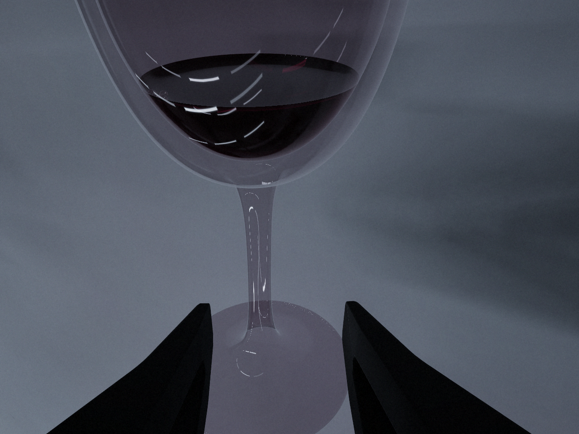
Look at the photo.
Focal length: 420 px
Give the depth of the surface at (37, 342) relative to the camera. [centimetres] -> 38.0
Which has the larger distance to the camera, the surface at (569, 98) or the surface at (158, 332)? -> surface at (158, 332)
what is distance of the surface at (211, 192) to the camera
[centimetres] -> 19.3
